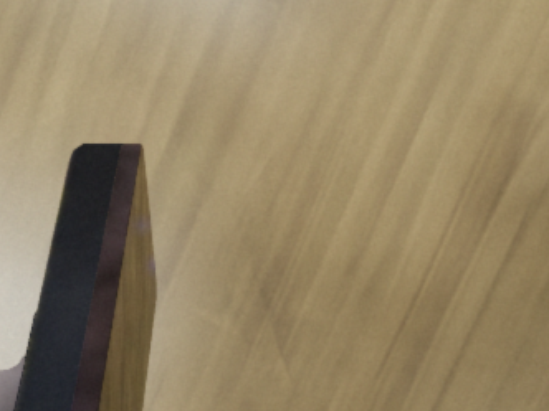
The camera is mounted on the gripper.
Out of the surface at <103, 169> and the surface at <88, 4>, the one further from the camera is the surface at <88, 4>.
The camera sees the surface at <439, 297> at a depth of 9 inches.
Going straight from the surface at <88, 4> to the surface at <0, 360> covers 3 inches.
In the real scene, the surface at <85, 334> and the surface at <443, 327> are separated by 7 inches, point to point.
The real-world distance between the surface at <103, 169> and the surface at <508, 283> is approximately 6 inches.
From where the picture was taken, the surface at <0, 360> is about 10 inches away.
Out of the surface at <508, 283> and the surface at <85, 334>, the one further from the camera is the surface at <508, 283>.
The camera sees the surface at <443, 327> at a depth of 10 inches.
